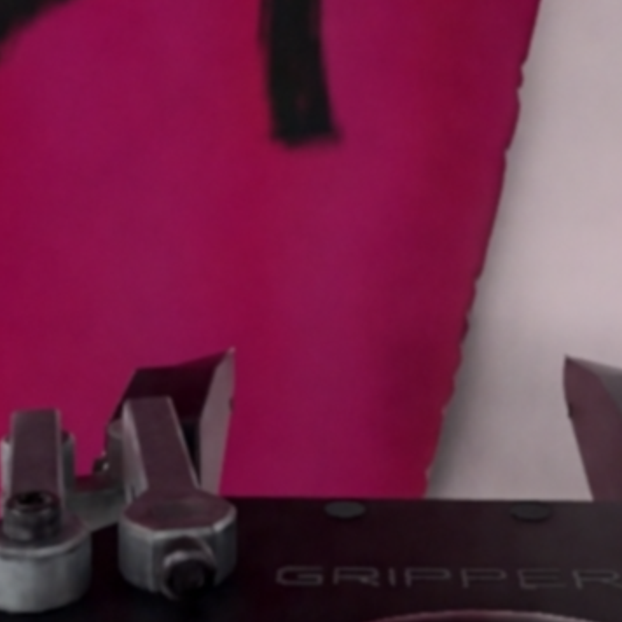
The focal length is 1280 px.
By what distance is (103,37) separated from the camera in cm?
31.5

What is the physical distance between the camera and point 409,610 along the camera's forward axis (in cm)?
11.9

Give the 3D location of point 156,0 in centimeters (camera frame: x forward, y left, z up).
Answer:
(31.5, 3.8, 7.7)

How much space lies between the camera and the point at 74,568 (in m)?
0.118

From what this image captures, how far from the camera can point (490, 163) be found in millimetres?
310

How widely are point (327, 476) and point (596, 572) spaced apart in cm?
17.1

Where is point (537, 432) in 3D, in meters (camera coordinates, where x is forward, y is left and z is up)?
(0.307, -0.054, -0.029)

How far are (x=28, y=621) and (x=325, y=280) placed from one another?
19.1 centimetres

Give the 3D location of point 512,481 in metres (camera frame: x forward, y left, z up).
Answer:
(0.306, -0.048, -0.040)

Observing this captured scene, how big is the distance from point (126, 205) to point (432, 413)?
8.9 centimetres

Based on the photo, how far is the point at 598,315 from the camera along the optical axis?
1.017 feet

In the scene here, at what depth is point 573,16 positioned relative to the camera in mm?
320

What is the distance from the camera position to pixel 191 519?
12.2 cm

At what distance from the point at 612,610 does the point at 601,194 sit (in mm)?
208

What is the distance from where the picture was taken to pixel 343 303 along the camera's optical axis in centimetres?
30.1

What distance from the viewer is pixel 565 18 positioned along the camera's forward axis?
0.320 meters
